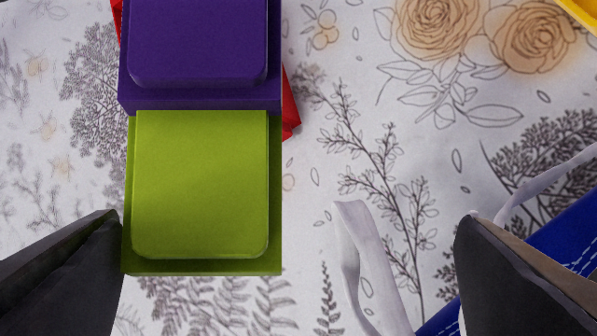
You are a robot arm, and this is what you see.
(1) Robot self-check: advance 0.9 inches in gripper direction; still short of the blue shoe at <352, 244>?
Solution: yes
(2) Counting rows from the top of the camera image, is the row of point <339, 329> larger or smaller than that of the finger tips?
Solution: The row number is larger for point <339, 329>.
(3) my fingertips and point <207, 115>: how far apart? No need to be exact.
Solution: That's about 1 inch.
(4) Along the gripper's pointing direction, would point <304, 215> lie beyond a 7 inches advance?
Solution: no
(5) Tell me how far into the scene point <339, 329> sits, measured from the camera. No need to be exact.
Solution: Its depth is about 11 inches.
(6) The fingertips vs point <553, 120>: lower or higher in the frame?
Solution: In the frame, the fingertips appear lower than point <553, 120>.
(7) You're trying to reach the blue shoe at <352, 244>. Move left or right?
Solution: The blue shoe at <352, 244>? right.
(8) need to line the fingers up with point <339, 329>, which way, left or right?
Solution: Easy: right.
